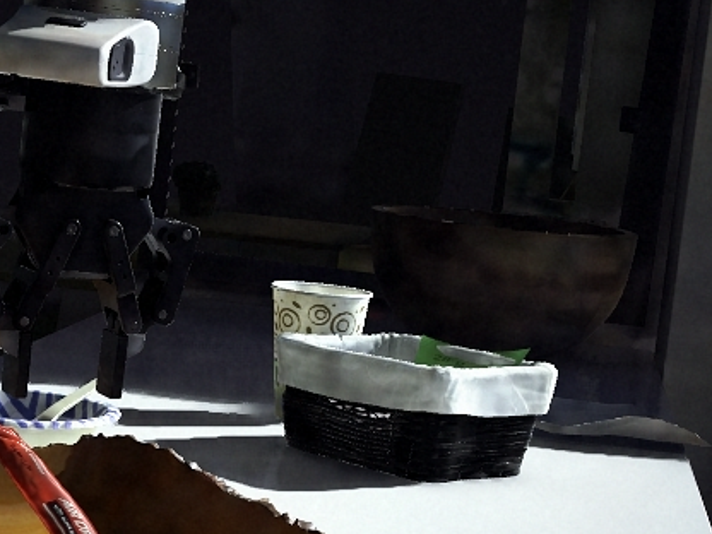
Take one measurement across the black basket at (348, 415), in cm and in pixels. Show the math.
Real span ≈ 20.4 cm
Opposite edges: (277, 379), (531, 432)
Apparent span = sqrt((531 - 277)^2 + (432 - 379)^2) = 259 px
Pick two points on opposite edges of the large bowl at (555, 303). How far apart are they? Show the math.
Real span ≈ 28.2 cm
Opposite edges: (373, 267), (619, 298)
Apparent span = sqrt((619 - 373)^2 + (298 - 267)^2) = 248 px
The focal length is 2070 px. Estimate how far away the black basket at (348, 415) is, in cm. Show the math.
Depth = focal length * real span / apparent span = 2070 * 20.4 / 259 = 163.0 cm
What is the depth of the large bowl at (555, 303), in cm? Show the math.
Depth = focal length * real span / apparent span = 2070 * 28.2 / 248 = 235.4 cm
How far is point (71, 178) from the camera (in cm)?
111.8
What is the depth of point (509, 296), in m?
2.301
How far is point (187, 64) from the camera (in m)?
2.673
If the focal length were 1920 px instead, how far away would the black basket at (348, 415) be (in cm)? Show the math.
Depth = focal length * real span / apparent span = 1920 * 20.4 / 259 = 151.2 cm
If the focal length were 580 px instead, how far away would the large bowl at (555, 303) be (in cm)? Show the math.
Depth = focal length * real span / apparent span = 580 * 28.2 / 248 = 66.0 cm
